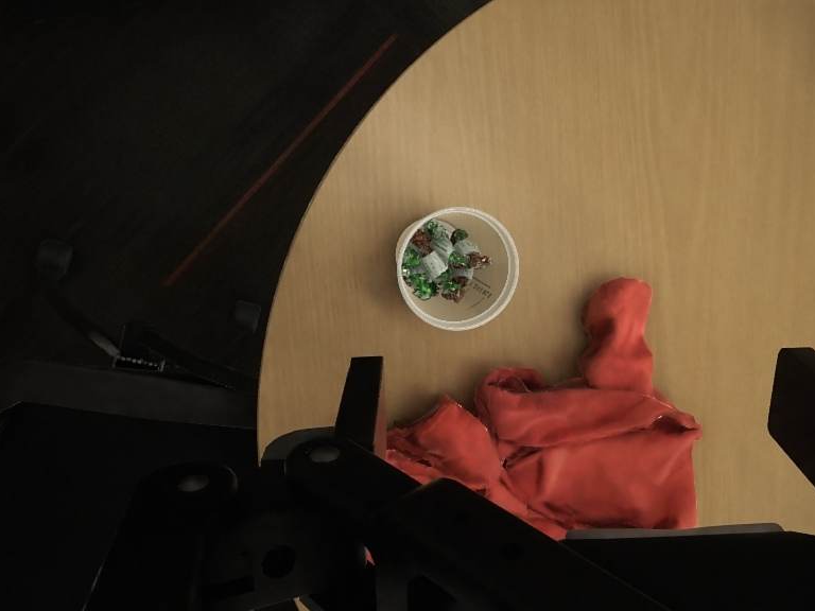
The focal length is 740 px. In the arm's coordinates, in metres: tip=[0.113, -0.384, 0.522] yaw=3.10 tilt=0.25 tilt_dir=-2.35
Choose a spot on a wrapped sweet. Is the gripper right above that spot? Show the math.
Wrapped sweet: at (438, 267)
Spot straight below the gripper: (369, 228)
Error right in the picture: about 0.051 m
Error up in the picture: about -0.030 m
Picture right, in the arm's axes = (cos(yaw), sin(yaw)) = (cos(3.10), sin(3.10)) = (-0.999, 0.042)
Picture up, in the arm's axes = (-sin(yaw), cos(yaw)) = (-0.042, -0.999)
Move = error right * picture right + error up * picture up = 0.051 * (-0.999, 0.042) + (-0.030) * (-0.042, -0.999) = (-0.050, 0.032) m
Goal = tip + move = (0.113, -0.384) + (-0.050, 0.032) = (0.063, -0.352) m
Length of the move = sqrt((-0.050)^2 + 0.032^2) = 0.059 m
Lined up (within 0.02 m)? 0.059 >= 0.02, so no
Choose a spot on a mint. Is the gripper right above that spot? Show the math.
Mint: at (474, 259)
Spot straight below the gripper: (369, 228)
Error right in the picture: about 0.079 m
Error up in the picture: about -0.022 m
Picture right, in the arm's axes = (cos(yaw), sin(yaw)) = (cos(3.10), sin(3.10)) = (-0.999, 0.042)
Picture up, in the arm's axes = (-sin(yaw), cos(yaw)) = (-0.042, -0.999)
Move = error right * picture right + error up * picture up = 0.079 * (-0.999, 0.042) + (-0.022) * (-0.042, -0.999) = (-0.078, 0.025) m
Goal = tip + move = (0.113, -0.384) + (-0.078, 0.025) = (0.035, -0.359) m
Length of the move = sqrt((-0.078)^2 + 0.025^2) = 0.082 m
Lined up (within 0.02 m)? 0.082 >= 0.02, so no
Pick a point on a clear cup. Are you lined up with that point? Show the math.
Clear cup: at (475, 306)
Spot straight below the gripper: (369, 228)
Error right in the picture: about 0.075 m
Error up in the picture: about -0.058 m
Picture right, in the arm's axes = (cos(yaw), sin(yaw)) = (cos(3.10), sin(3.10)) = (-0.999, 0.042)
Picture up, in the arm's axes = (-sin(yaw), cos(yaw)) = (-0.042, -0.999)
Move = error right * picture right + error up * picture up = 0.075 * (-0.999, 0.042) + (-0.058) * (-0.042, -0.999) = (-0.072, 0.061) m
Goal = tip + move = (0.113, -0.384) + (-0.072, 0.061) = (0.041, -0.323) m
Length of the move = sqrt((-0.072)^2 + 0.061^2) = 0.094 m
Lined up (within 0.02 m)? 0.094 >= 0.02, so no
